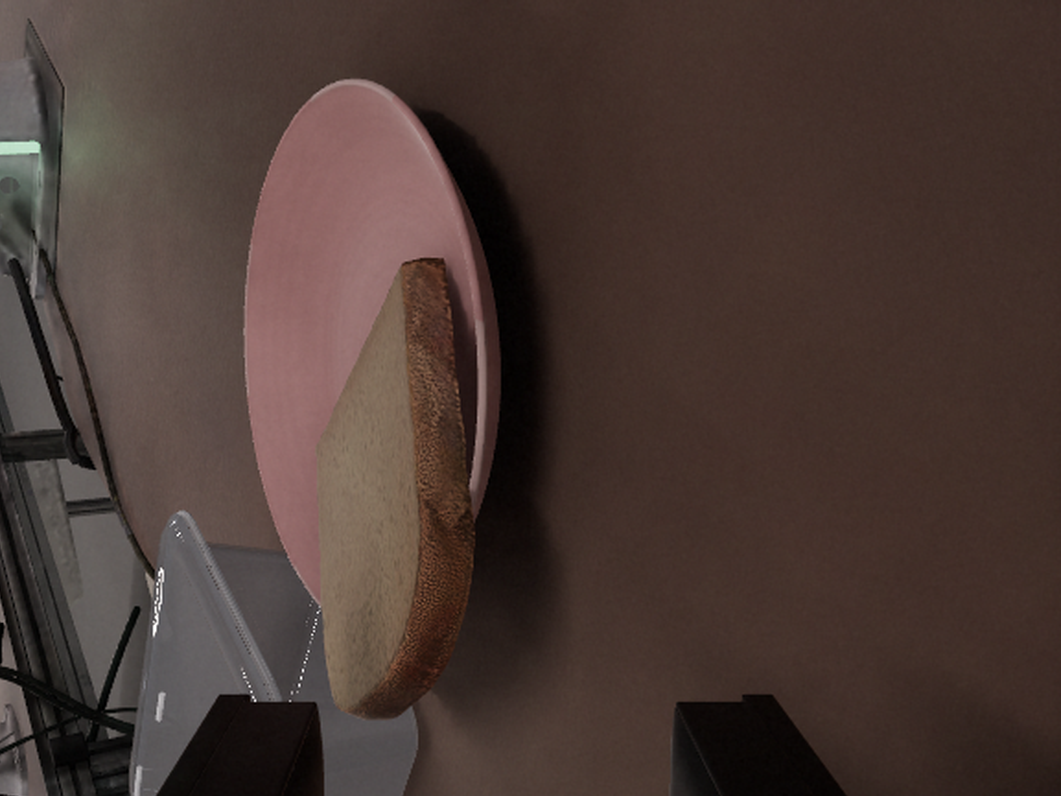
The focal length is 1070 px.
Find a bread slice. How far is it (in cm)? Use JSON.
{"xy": [391, 535], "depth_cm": 33.7}
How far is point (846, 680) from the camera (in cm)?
24.3
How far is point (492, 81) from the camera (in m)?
0.35
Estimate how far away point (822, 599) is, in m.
0.25
